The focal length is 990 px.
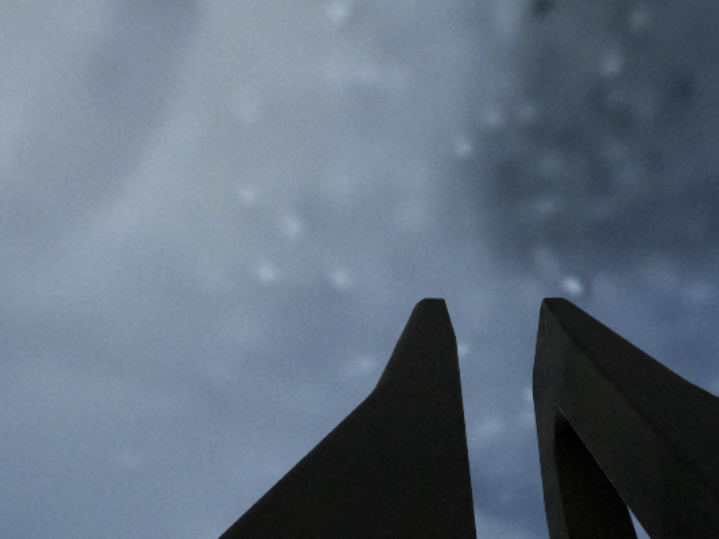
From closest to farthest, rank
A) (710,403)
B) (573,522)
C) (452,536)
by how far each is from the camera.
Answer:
(452,536) → (710,403) → (573,522)

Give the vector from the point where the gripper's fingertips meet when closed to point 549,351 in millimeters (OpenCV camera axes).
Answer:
(6, 1, -10)

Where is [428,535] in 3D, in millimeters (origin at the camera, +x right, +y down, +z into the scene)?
(4, 16, 61)

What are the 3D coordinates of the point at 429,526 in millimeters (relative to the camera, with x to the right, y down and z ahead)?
(4, 16, 62)

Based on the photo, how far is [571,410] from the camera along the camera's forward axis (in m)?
0.104

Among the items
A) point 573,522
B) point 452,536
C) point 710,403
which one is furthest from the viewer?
point 573,522

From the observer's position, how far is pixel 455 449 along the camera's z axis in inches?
2.91

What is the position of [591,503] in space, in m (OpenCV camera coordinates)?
(0.025, 0.026, 0.109)

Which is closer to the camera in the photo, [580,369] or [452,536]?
[452,536]

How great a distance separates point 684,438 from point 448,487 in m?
0.021

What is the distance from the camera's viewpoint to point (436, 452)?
0.241ft

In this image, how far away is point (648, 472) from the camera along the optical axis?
0.080m

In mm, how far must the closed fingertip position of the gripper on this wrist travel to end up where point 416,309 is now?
14

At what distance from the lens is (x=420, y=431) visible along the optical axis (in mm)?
77

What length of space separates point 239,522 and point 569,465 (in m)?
0.058

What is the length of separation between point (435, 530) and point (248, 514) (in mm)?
12

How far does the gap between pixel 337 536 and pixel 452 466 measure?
0.043 feet

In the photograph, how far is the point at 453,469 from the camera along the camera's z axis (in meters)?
0.070

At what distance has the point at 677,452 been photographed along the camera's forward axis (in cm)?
7.3

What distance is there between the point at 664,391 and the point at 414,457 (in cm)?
2.7

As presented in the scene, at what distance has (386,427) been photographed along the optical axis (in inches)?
3.08

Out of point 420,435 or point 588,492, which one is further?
point 588,492

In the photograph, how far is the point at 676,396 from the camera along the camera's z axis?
85mm

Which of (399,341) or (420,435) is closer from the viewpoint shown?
(420,435)
